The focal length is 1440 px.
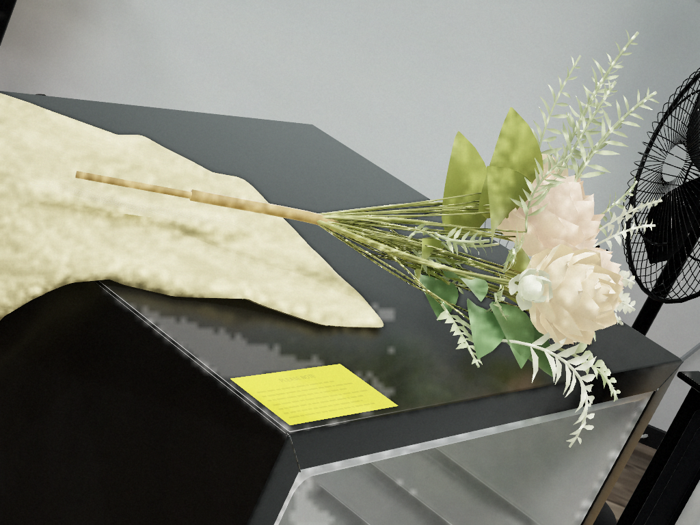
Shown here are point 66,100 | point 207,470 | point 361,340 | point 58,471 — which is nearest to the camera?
point 207,470

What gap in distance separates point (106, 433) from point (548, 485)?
15.37 inches

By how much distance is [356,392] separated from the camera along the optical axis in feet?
2.087

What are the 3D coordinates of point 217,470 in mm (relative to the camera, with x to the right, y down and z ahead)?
(-55, 85, 590)

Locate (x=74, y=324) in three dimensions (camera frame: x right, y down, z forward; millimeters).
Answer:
(-122, 27, 636)

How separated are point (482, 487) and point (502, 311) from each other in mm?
263

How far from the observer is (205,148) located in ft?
2.917

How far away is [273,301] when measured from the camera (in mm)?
679

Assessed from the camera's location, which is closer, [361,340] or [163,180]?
[361,340]

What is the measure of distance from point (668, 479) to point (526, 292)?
0.814ft

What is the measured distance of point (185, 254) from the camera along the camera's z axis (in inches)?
26.81

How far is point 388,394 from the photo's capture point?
0.650m

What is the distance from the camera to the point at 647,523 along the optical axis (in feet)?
2.948

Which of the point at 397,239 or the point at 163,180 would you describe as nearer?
the point at 397,239

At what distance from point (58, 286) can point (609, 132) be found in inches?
12.33

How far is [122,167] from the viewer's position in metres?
0.773

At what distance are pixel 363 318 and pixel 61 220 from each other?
0.520 feet

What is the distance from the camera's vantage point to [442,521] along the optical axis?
98.1cm

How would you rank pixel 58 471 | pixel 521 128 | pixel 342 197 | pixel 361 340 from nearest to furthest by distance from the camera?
pixel 58 471 → pixel 361 340 → pixel 521 128 → pixel 342 197

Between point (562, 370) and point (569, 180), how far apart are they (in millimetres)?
105

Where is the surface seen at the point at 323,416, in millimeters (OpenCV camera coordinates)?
(-11, 64, 597)

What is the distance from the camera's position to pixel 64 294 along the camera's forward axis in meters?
0.639

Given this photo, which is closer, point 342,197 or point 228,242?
point 228,242
